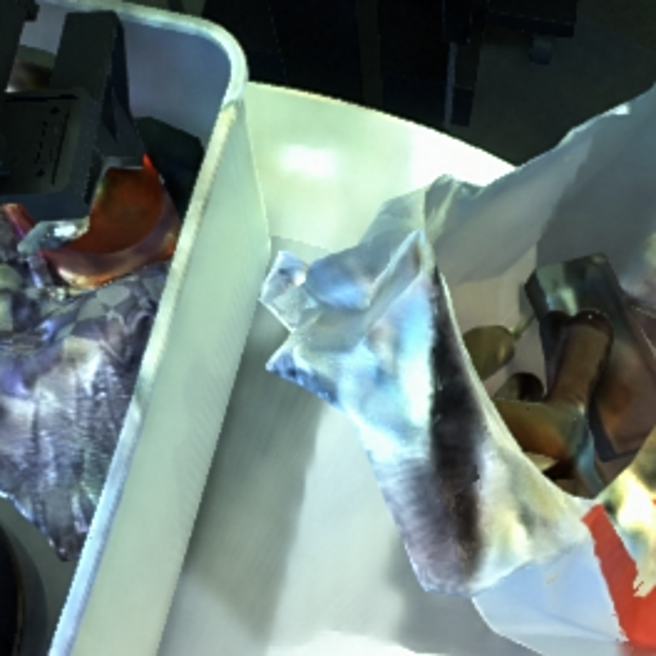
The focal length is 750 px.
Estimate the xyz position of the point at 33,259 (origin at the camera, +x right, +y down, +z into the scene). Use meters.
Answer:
(-0.140, -0.030, 0.433)

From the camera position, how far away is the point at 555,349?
1.394ft

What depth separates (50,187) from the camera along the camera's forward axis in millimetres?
309

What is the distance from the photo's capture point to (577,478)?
1.194 ft

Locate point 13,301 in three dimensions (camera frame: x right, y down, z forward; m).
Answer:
(-0.149, -0.009, 0.427)

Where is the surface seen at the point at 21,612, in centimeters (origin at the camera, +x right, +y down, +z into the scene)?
(-13.3, 13.0, 36.4)

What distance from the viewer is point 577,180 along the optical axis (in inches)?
17.98

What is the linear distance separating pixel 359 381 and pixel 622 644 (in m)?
0.18

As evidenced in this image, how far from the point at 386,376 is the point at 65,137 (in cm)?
15.7

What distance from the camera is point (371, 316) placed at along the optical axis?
26.3 centimetres

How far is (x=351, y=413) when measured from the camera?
25.0 centimetres

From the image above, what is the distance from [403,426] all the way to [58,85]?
0.20m

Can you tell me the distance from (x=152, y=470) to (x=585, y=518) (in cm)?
19.0

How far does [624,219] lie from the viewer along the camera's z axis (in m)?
0.49

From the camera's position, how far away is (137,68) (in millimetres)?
419

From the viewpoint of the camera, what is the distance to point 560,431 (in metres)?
0.37
